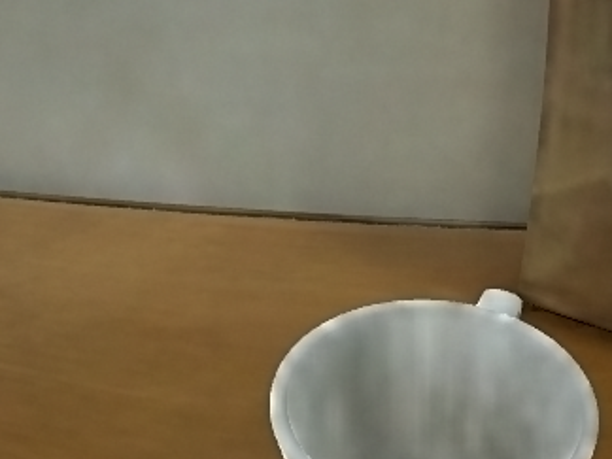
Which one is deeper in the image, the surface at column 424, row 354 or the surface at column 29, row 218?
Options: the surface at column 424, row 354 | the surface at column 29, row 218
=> the surface at column 29, row 218
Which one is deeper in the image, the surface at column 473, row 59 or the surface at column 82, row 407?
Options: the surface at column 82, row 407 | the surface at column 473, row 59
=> the surface at column 473, row 59
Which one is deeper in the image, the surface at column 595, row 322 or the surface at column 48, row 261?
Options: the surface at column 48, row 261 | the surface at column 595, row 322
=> the surface at column 48, row 261
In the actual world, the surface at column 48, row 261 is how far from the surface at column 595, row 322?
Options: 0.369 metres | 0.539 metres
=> 0.369 metres
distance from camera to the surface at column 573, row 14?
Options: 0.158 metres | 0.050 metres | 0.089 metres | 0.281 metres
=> 0.281 metres
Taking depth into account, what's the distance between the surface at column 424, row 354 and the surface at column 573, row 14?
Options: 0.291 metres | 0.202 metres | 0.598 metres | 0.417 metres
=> 0.202 metres
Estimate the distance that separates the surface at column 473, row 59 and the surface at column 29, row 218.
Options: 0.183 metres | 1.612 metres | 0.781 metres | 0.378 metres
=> 0.378 metres
